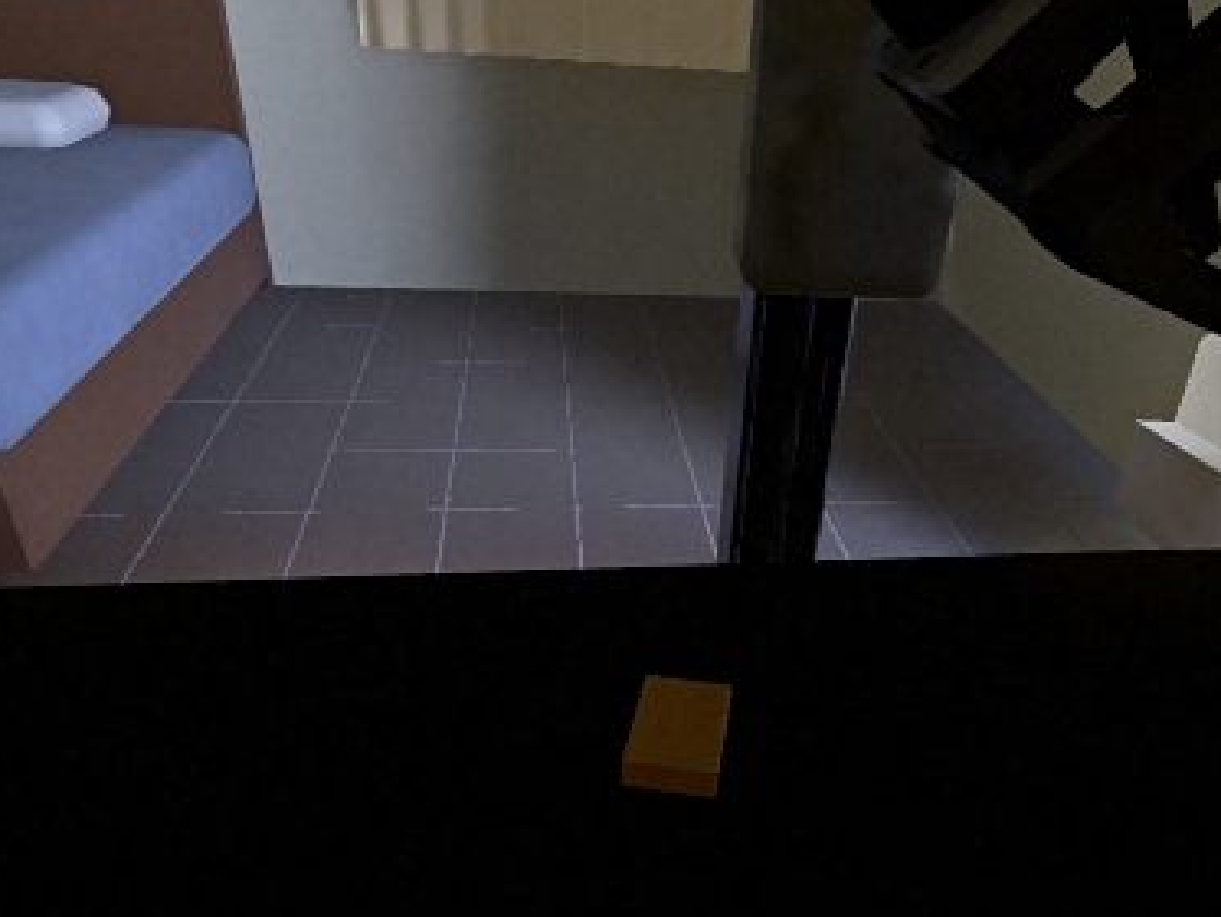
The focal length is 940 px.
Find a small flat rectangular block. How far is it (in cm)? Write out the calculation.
Location: (685, 722)
Endpoints: (632, 728), (722, 742)
Size in pixels = √((722 - 632)² + (742 - 728)²) = 91 px
Real size ≈ 3.4 cm
Depth = focal length × real size / size in pixels = 940 × 3.4 / 91 = 35.1 cm
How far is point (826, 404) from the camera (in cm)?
95.3
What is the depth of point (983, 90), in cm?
14.8
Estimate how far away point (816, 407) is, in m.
0.970
